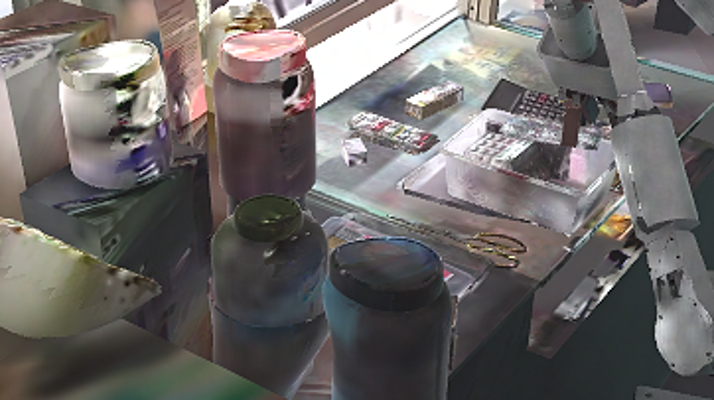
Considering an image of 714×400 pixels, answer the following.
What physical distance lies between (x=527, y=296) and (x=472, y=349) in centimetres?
13.8

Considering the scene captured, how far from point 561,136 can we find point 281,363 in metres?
0.55

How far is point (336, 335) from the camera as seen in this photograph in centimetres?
100.0

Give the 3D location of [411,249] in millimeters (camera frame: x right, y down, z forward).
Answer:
(54, 50, 1014)

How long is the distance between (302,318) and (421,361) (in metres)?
0.13

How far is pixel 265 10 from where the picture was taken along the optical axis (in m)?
1.21

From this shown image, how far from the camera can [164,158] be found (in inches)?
39.73

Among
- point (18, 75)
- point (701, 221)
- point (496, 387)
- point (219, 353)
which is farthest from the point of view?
point (701, 221)

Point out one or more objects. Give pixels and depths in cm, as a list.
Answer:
- large translucent plastic box (509, 194): 142.0 cm
- jar (113, 134): 96.0 cm

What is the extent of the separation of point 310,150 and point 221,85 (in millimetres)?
128

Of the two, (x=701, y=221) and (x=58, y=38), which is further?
(x=701, y=221)

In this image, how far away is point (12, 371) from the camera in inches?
32.93

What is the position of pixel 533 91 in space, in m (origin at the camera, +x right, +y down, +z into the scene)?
(0.313, -0.194, 1.785)

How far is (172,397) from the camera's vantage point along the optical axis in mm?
813

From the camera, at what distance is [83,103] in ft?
3.09

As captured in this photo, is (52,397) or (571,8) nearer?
(52,397)

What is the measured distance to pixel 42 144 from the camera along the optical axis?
1.00 metres

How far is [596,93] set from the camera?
44.02 inches
